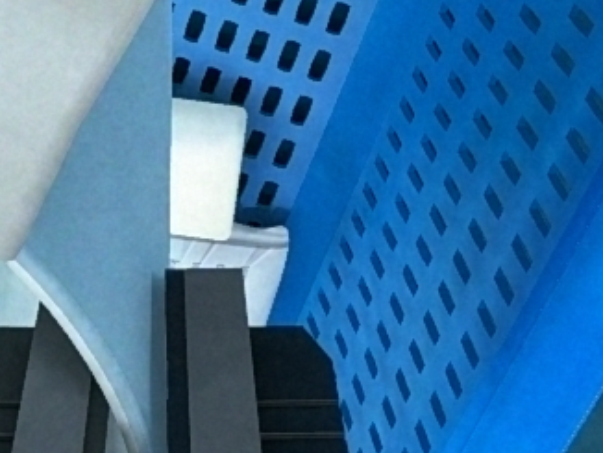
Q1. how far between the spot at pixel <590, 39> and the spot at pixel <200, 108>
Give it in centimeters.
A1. 9.9 centimeters.

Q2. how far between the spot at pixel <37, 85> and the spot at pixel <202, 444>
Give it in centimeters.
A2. 2.9 centimeters.

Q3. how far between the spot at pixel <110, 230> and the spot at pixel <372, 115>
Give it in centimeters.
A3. 21.8 centimeters.

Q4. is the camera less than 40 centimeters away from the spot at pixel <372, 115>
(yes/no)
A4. Yes.

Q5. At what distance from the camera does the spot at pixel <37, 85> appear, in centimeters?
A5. 8.5 centimeters.

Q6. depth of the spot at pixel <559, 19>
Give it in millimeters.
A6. 256 millimeters.

